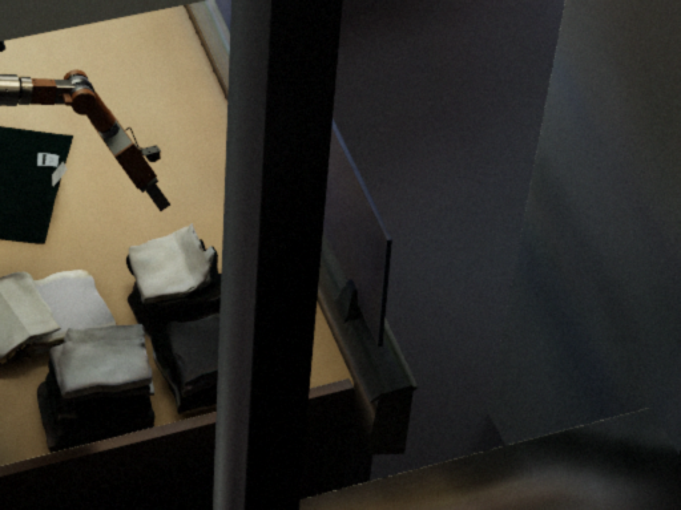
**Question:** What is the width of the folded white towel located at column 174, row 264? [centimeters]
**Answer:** About 16 centimeters, judging by the image.

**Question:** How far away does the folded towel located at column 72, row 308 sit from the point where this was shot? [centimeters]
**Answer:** Estimated at 443 centimeters.

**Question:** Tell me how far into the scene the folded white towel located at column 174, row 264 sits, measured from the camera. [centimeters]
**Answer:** It's 446 centimeters away.

